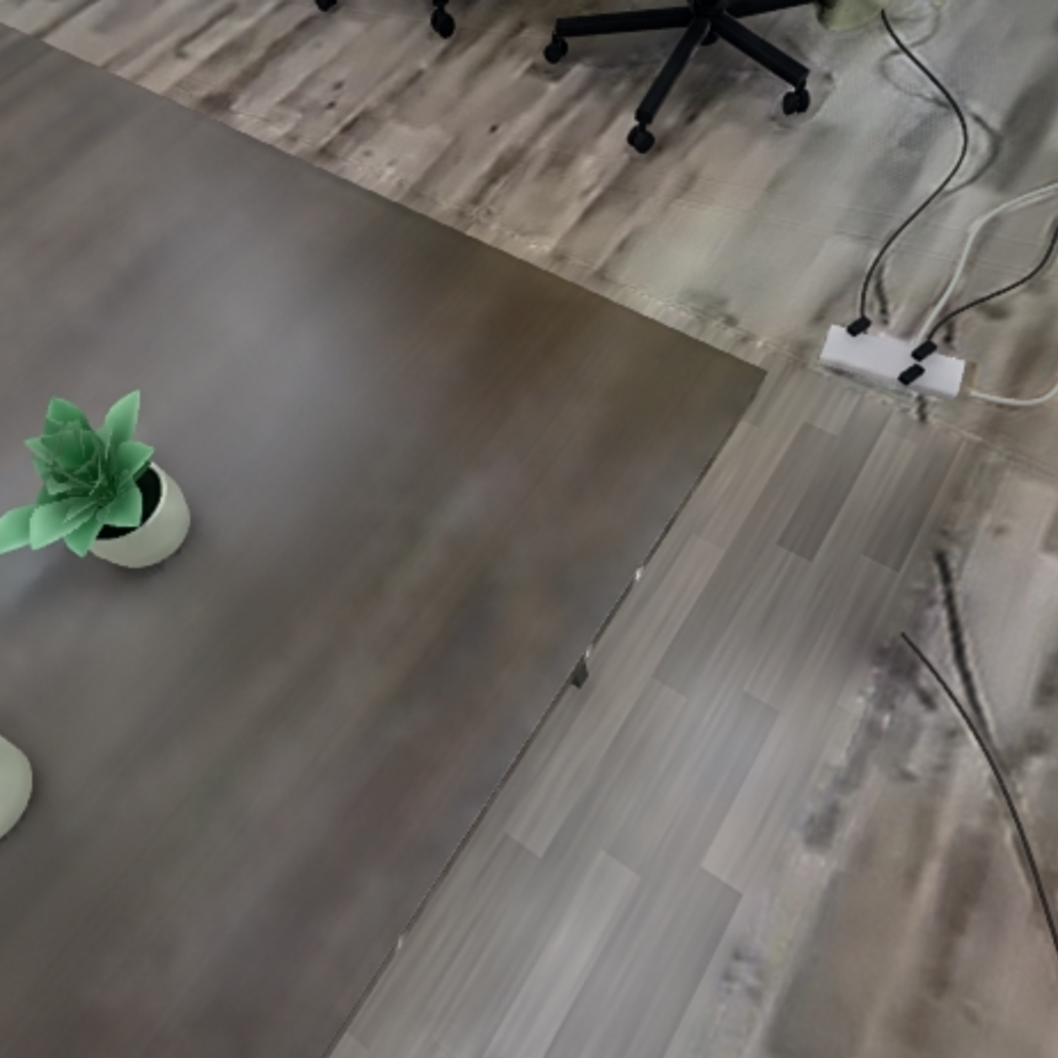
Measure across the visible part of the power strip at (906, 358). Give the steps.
Real size: about 25.6 cm
Opposite edges: (827, 335), (961, 374)
Size in the image = sqrt((961 - 827)^2 + (374 - 335)^2) = 140 px
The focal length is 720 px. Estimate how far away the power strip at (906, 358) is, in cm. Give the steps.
Distance from the camera = focal length * real size / size in the image = 720 * 25.6 / 140 = 131.7 cm
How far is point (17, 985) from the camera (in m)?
0.351
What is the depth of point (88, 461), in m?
0.392
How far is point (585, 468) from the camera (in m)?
0.466
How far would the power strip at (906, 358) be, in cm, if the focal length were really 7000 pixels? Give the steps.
Distance from the camera = focal length * real size / size in the image = 7000 * 25.6 / 140 = 1280.0 cm
